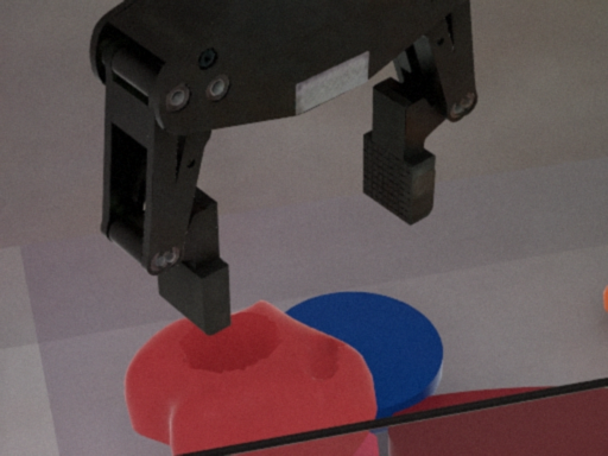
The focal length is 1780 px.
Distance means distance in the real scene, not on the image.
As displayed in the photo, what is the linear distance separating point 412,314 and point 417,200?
83 millimetres

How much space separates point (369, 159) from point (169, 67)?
97mm

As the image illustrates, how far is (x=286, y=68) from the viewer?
37.3 cm

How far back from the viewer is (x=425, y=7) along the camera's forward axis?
39.4 centimetres

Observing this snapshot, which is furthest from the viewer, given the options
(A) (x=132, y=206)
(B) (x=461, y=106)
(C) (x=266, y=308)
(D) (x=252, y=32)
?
(C) (x=266, y=308)

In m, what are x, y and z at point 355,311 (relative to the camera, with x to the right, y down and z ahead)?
(0.015, 0.024, 0.510)

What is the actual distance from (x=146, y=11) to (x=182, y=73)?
0.019 metres

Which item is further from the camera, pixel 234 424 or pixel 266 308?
pixel 266 308

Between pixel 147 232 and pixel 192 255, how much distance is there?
19 mm

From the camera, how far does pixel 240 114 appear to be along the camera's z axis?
1.217 ft

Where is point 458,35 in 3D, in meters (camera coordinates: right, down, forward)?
(0.036, -0.045, 0.412)

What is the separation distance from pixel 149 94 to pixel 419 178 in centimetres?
9.3

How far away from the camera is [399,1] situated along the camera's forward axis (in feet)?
1.269

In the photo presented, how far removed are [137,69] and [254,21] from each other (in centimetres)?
2.6

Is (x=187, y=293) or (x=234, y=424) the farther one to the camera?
(x=234, y=424)

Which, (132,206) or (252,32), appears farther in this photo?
(132,206)

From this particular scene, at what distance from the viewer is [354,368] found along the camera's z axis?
443 millimetres

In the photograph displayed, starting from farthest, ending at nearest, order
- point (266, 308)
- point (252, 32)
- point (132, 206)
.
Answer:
point (266, 308), point (132, 206), point (252, 32)

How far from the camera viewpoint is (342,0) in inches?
14.74

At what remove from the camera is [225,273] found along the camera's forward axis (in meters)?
0.398

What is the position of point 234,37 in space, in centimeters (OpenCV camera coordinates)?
(-1.4, -3.8, 35.9)

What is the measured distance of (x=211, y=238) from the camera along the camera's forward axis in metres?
0.394

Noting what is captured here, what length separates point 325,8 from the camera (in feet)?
1.222
